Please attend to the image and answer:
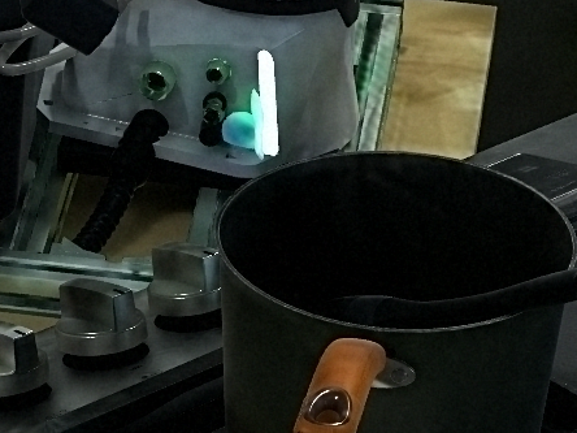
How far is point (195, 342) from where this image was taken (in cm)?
262.3

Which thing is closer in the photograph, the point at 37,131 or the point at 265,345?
the point at 265,345

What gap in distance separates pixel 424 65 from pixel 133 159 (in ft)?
1.14

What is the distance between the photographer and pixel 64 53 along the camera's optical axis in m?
3.02

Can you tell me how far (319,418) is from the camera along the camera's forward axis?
2204mm

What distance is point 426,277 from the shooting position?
8.280ft

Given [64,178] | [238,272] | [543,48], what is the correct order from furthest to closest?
[543,48]
[64,178]
[238,272]

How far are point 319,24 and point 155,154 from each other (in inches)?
5.58

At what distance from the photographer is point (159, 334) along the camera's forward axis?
264.3cm

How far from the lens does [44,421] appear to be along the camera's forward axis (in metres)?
2.53

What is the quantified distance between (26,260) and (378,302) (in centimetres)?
62.5

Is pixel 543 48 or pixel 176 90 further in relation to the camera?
pixel 543 48

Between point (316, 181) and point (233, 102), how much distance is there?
0.63m

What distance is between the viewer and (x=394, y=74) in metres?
3.36

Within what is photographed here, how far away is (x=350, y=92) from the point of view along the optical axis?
316.2cm

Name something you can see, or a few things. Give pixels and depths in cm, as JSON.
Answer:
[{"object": "range knob", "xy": [9, 354], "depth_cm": 254.7}]

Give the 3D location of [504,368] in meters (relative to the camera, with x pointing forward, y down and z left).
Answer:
(2.374, 0.078, -0.111)

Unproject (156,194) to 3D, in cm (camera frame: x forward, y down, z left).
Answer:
(317.3, -1.5, 9.1)
